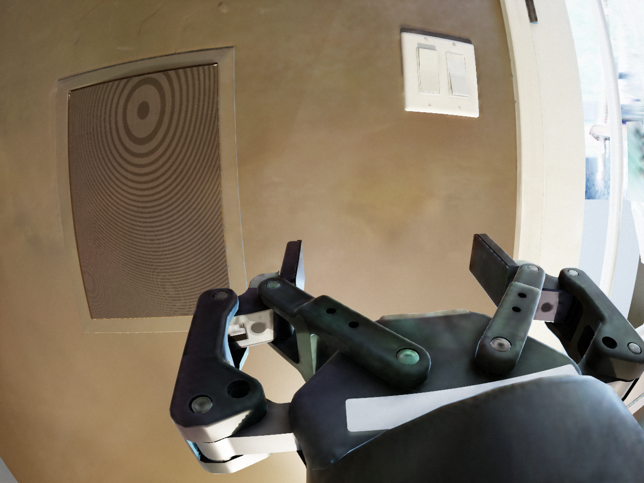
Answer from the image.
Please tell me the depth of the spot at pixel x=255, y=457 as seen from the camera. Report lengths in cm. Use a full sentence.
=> The camera is separated from the spot at pixel x=255, y=457 by 7.6 cm.
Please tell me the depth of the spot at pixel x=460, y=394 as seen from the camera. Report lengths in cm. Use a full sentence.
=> The camera is separated from the spot at pixel x=460, y=394 by 6.9 cm.
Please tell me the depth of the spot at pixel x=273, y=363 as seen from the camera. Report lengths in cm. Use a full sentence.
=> The camera is separated from the spot at pixel x=273, y=363 by 43.8 cm.
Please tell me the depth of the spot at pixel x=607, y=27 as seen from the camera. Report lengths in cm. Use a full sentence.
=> The camera is separated from the spot at pixel x=607, y=27 by 42.1 cm.
